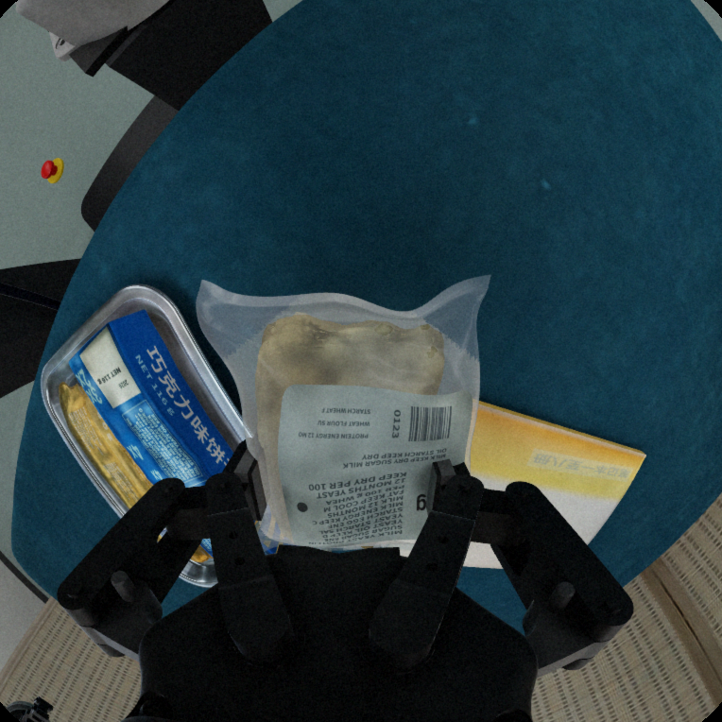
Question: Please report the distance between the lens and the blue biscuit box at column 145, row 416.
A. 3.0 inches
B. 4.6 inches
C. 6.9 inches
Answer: C

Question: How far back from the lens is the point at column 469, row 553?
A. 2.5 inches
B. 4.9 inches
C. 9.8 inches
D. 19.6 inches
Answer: C

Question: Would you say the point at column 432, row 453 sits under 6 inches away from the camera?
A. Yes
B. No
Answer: A

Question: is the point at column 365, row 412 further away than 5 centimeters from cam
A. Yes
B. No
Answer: A

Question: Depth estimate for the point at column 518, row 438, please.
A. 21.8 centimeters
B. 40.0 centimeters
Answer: A

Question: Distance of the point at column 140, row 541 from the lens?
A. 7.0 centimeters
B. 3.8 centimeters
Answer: A

